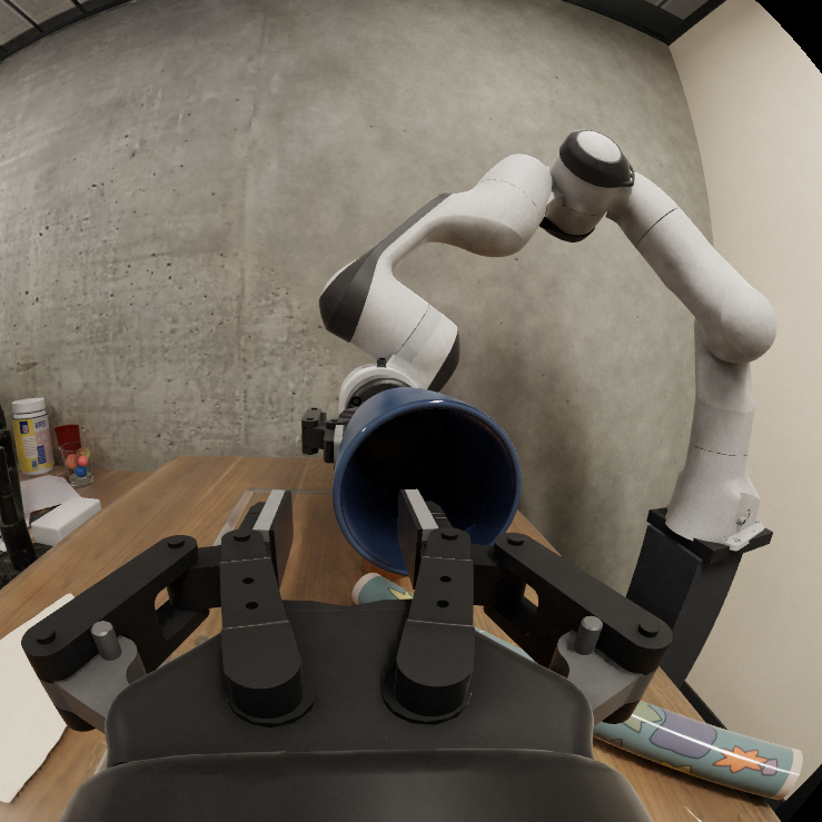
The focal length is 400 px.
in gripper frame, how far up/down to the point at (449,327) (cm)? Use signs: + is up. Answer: +8.4
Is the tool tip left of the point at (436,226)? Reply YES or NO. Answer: YES
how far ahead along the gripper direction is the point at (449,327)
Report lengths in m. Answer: 0.325
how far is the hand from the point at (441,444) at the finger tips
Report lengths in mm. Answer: 131
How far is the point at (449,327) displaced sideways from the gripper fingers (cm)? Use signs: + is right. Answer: +12.4
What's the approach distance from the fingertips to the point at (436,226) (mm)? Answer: 361
